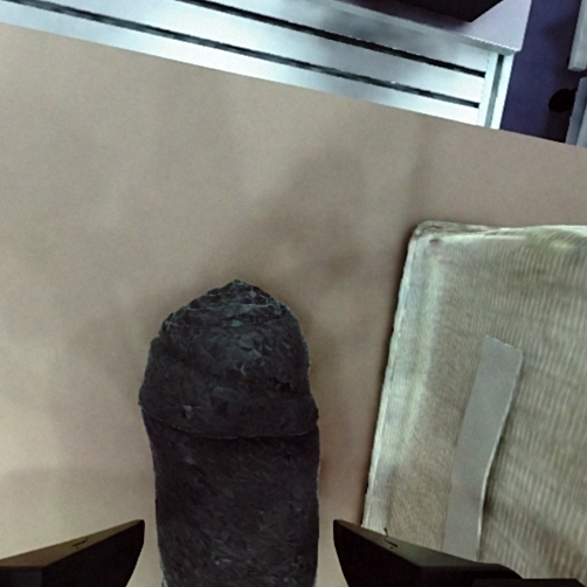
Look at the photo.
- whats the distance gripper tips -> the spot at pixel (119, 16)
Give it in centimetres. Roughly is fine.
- 37 cm
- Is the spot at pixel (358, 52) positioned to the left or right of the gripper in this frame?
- right
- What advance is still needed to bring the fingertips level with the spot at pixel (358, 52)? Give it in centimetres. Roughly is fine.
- 14 cm
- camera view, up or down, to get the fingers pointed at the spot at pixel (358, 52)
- up
